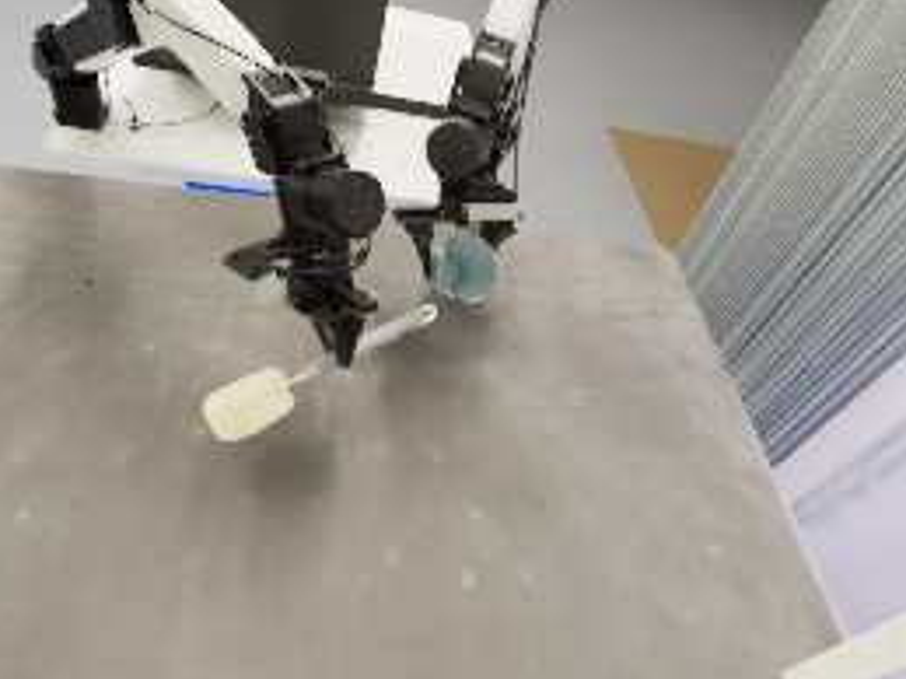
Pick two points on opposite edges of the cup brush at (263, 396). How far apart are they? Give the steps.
Real size: about 13.6 cm
Opposite edges: (210, 424), (337, 360)
Size in the image = sqrt((337 - 210)^2 + (424 - 360)^2) = 142 px
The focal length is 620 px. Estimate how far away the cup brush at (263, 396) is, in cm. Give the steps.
Distance from the camera = focal length * real size / size in the image = 620 * 13.6 / 142 = 59.4 cm
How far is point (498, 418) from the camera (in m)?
0.764
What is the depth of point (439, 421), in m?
0.737
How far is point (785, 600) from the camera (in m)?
0.702
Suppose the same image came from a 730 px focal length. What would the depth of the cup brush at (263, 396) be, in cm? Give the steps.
Distance from the camera = focal length * real size / size in the image = 730 * 13.6 / 142 = 69.9 cm
